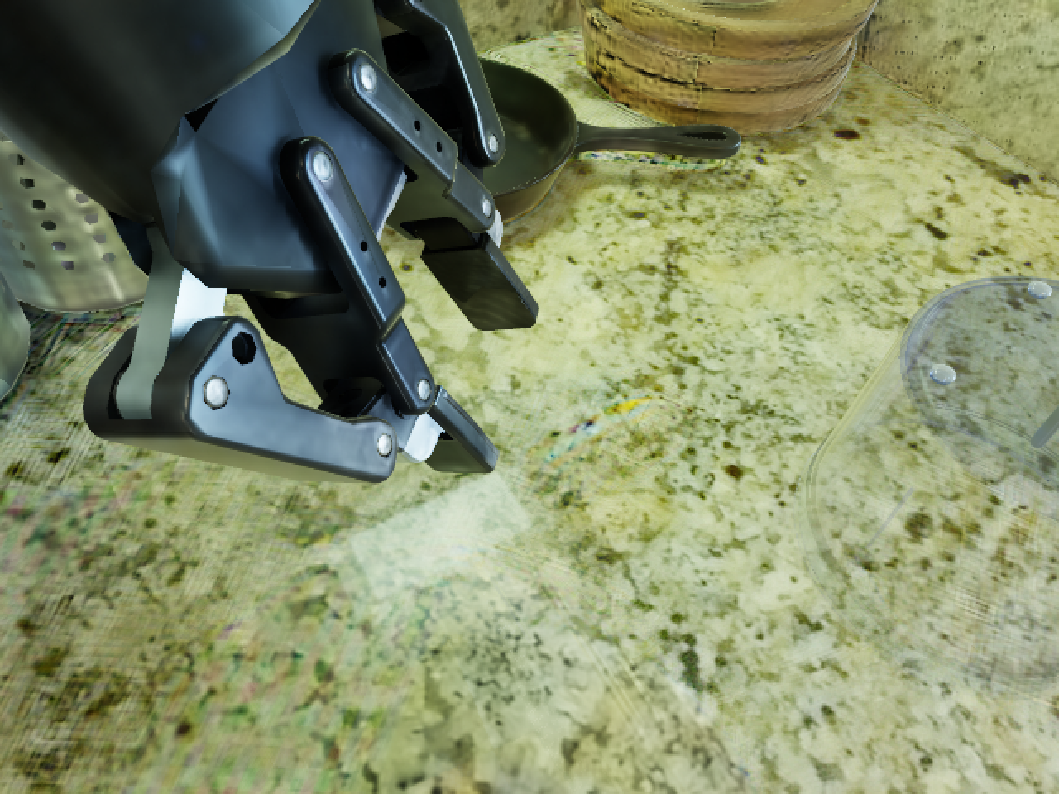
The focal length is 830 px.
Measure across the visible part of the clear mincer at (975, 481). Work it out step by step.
True size ~ 15.5 cm
Opposite edges: (975, 279), (975, 696)
Apparent size = 696 - 279 = 417 px
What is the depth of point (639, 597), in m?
0.334
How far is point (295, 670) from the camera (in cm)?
31.0
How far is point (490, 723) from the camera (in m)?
0.300
